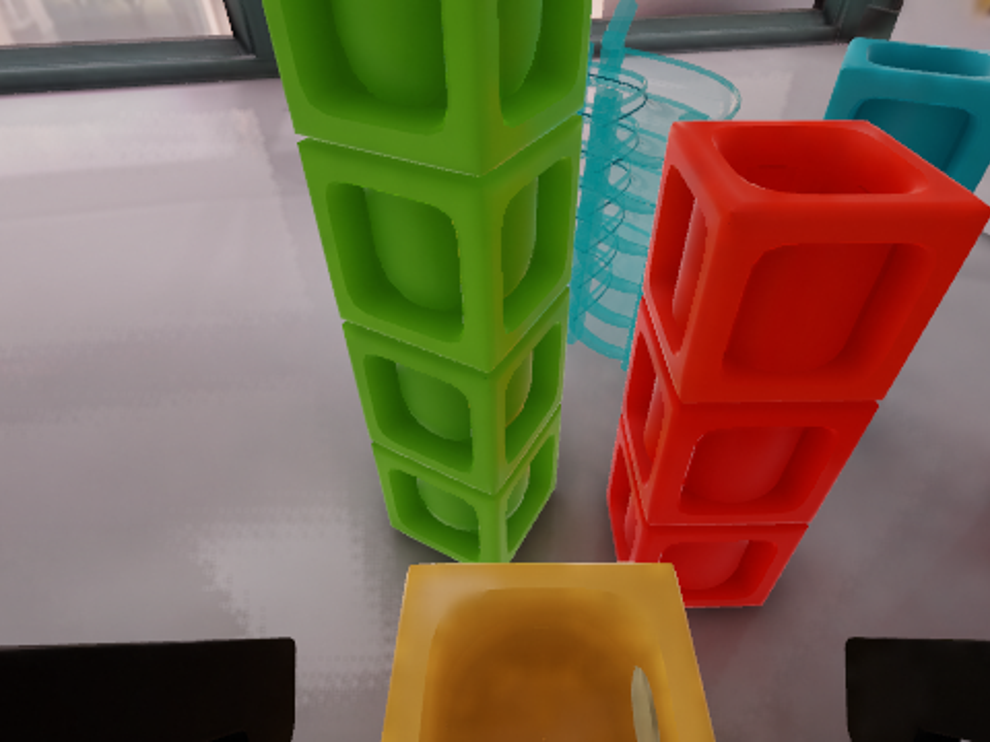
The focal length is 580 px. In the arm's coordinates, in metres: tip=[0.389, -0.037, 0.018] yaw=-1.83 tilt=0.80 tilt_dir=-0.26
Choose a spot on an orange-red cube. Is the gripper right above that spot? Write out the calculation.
Orange-red cube: at (735, 450)
Where the gripper would land: (567, 704)
Error right in the picture ≈ 0.043 m
Error up in the picture ≈ 0.056 m
Picture right, in the arm's axes = (cos(yaw), sin(yaw)) = (cos(-1.83), sin(-1.83)) = (-0.256, -0.967)
Picture up, in the arm's axes = (-sin(yaw), cos(yaw)) = (0.967, -0.256)
Move = error right × picture right + error up × picture up = 0.043 × (-0.256, -0.967) + 0.056 × (0.967, -0.256) = (0.043, -0.056) m
Target = tip + move = (0.389, -0.037) + (0.043, -0.056) = (0.432, -0.093) m
Distance to move = √(0.043² + (-0.056)²) = 0.071 m
Lined up (within 0.02 m)? 0.071 ≥ 0.02, so no
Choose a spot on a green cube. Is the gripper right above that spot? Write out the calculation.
Green cube: at (448, 293)
Where the gripper would land: (567, 704)
Error right in the picture ≈ -0.024 m
Error up in the picture ≈ 0.072 m
Picture right, in the arm's axes = (cos(yaw), sin(yaw)) = (cos(-1.83), sin(-1.83)) = (-0.256, -0.967)
Picture up, in the arm's axes = (-sin(yaw), cos(yaw)) = (0.967, -0.256)
Move = error right × picture right + error up × picture up = -0.024 × (-0.256, -0.967) + 0.072 × (0.967, -0.256) = (0.076, 0.005) m
Target = tip + move = (0.389, -0.037) + (0.076, 0.005) = (0.465, -0.032) m
Distance to move = √(0.076² + 0.005²) = 0.076 m
Lined up (within 0.02 m)? 0.076 ≥ 0.02, so no
